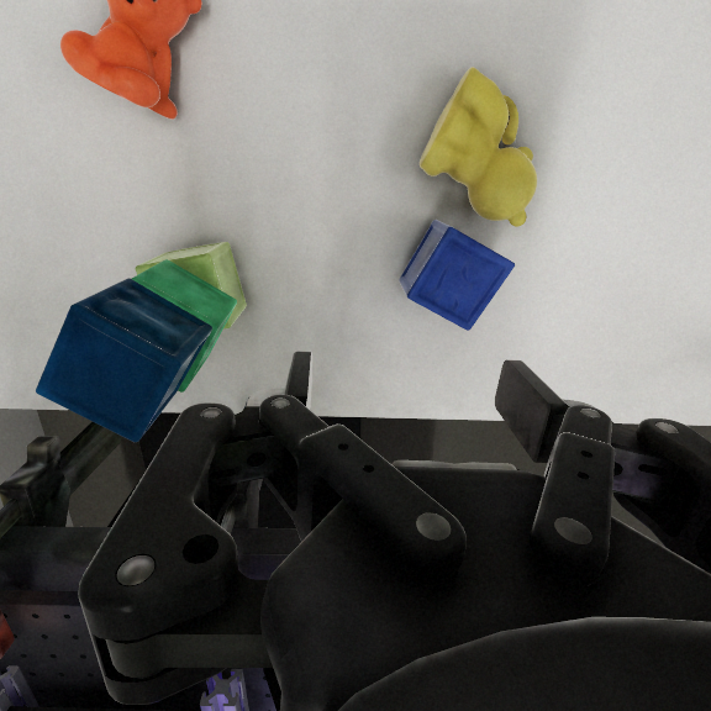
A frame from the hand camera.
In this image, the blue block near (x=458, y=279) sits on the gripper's right.
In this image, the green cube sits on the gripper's left.
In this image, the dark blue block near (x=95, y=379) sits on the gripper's left.
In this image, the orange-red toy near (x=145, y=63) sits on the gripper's left.
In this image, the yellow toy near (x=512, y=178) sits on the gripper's right.
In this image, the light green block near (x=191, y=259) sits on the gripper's left.
